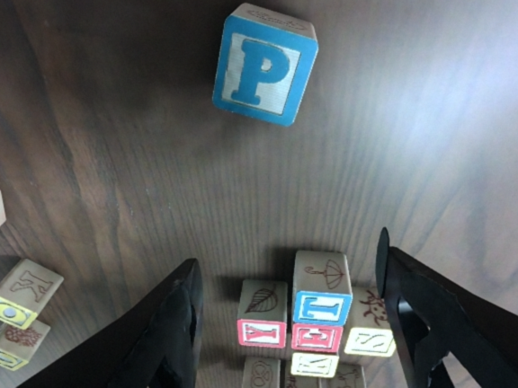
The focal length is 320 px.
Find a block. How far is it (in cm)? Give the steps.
Pixel: (29, 293)
Edges: (2, 280), (42, 308)
Apparent size = √((42 - 2)² + (308 - 280)²) = 49 px
Actual size ≈ 3.0 cm
Distance = focal length × actual size / apparent size = 320 × 3.0 / 49 = 19.6 cm
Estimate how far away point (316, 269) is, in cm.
18.3
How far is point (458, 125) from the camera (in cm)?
14.2
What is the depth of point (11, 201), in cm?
19.1
